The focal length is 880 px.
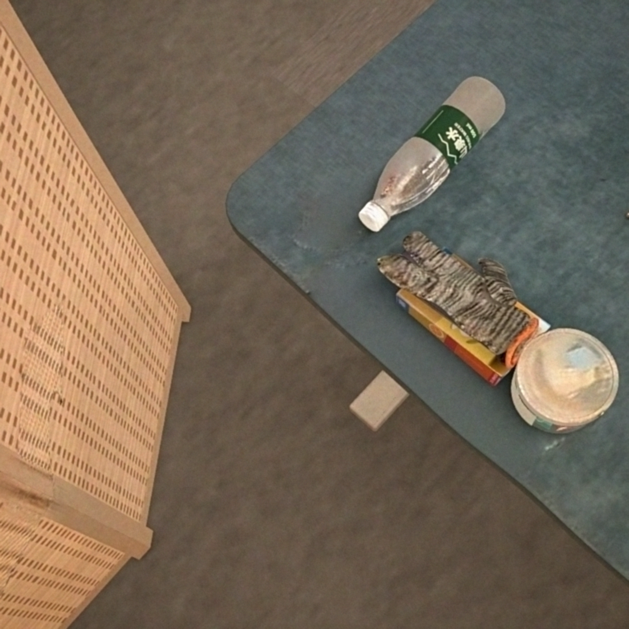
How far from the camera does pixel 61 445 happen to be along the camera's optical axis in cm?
127.4

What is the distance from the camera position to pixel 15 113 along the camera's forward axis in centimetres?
107.5

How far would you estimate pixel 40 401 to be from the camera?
1.20 metres

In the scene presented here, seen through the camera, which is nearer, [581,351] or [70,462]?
[581,351]

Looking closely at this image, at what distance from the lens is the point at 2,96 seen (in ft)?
3.40

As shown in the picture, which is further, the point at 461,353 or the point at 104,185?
the point at 104,185

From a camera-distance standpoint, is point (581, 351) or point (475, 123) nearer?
point (581, 351)

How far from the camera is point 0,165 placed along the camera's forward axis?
104.6 centimetres

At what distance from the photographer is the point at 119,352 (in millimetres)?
1484

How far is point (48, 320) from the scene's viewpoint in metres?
1.21

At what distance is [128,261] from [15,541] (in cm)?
49.6

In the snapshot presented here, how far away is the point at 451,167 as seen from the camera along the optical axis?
3.488ft

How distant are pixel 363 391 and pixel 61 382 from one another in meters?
0.68

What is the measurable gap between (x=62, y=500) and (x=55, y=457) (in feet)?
0.23

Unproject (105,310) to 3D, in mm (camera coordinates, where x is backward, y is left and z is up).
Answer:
(-1411, 334, 6)

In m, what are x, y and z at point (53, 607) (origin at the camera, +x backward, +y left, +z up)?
(-1.509, 0.445, -0.499)

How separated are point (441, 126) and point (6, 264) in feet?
1.81
